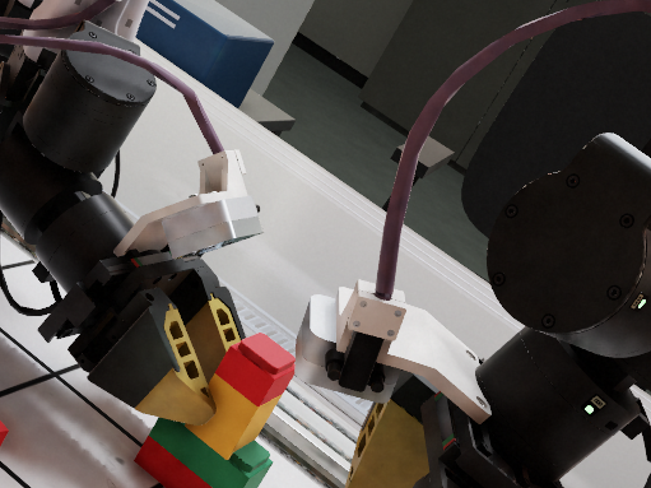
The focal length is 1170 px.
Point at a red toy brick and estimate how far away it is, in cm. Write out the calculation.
Location: (259, 384)
Edge pixels: (239, 392), (276, 344)
Size in pixels = sqrt((276 - 239)^2 + (392 - 344)^2) = 61 px
True size: about 3.6 cm
Depth = focal length * true size / size in pixels = 1170 * 3.6 / 61 = 69.0 cm
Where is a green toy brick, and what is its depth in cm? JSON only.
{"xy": [185, 449], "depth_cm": 66.0}
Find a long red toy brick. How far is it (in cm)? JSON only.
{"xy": [176, 477], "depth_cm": 66.5}
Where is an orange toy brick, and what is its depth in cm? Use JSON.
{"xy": [243, 419], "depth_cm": 64.2}
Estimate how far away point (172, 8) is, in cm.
150.6
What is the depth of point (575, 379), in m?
0.463
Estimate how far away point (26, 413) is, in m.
0.663
